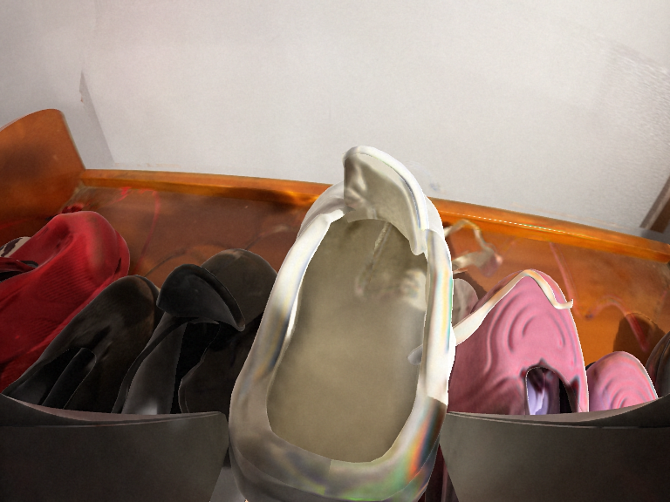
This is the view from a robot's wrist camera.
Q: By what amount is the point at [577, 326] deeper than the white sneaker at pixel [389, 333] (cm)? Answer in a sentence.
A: The offset in depth of the point at [577, 326] relative to the white sneaker at pixel [389, 333] is 13.3 centimeters.
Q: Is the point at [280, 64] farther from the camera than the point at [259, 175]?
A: no
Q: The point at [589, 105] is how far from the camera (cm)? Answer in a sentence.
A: The distance from the camera to the point at [589, 105] is 32.2 centimeters.
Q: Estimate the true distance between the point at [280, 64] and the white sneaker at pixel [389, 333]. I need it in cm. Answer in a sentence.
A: The distance of the point at [280, 64] from the white sneaker at pixel [389, 333] is about 36.1 centimeters.
